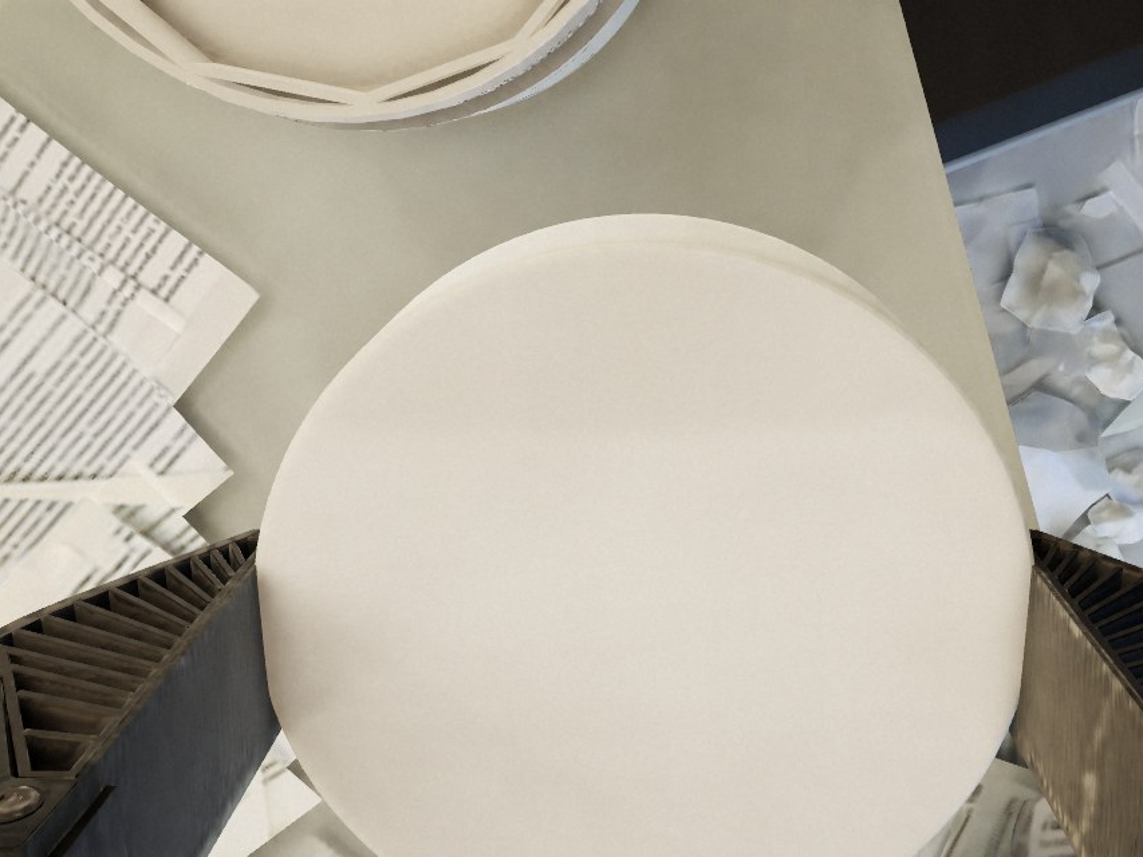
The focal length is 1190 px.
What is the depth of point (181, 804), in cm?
12.7
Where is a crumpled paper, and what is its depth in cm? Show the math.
Pixel: (1069, 283)
Edge pixels: (1038, 326), (1070, 231)
Apparent size = sqrt((1070 - 1038)**2 + (326 - 231)**2) = 100 px
Real size ~ 8.2 cm
Depth = focal length * real size / apparent size = 1190 * 8.2 / 100 = 97.6 cm
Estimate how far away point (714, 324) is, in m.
0.141
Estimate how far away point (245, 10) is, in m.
0.170
